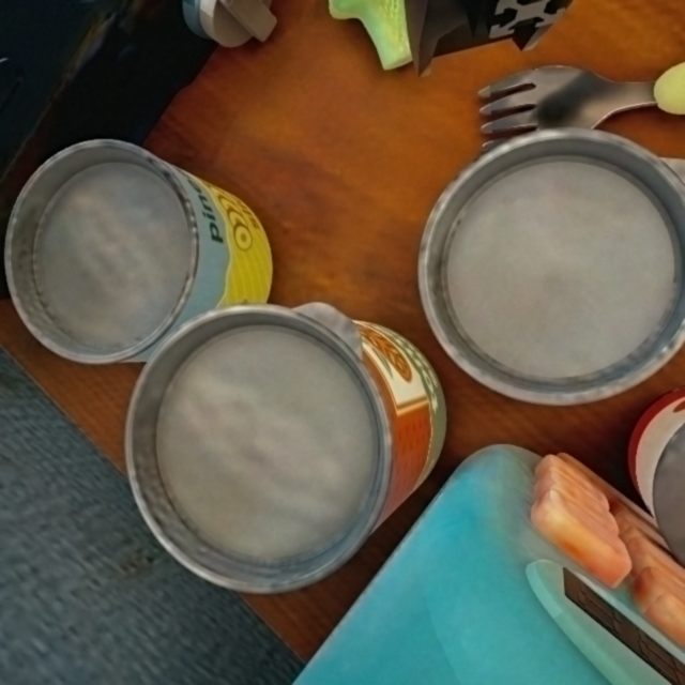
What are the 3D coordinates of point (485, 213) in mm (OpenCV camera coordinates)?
(37, -33, 174)

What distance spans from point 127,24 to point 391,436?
16.2 cm

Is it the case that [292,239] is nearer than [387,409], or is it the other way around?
[387,409]

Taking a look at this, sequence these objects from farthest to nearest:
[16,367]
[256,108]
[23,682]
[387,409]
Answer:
[16,367], [256,108], [23,682], [387,409]

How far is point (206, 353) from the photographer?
0.546ft

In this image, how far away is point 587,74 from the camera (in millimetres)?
206

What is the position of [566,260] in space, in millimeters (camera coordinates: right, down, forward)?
(55, -20, 169)

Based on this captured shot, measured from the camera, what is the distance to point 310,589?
9.38 inches

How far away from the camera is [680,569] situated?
14.2 centimetres

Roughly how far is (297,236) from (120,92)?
0.253 ft

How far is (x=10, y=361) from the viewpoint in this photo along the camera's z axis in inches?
11.62

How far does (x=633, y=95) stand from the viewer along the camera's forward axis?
203 millimetres

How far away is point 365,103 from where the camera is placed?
235 millimetres

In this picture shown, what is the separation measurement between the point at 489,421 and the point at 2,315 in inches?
7.85

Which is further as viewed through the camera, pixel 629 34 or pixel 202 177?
pixel 202 177

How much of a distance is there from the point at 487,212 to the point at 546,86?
0.06 m

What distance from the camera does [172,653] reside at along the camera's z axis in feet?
0.70

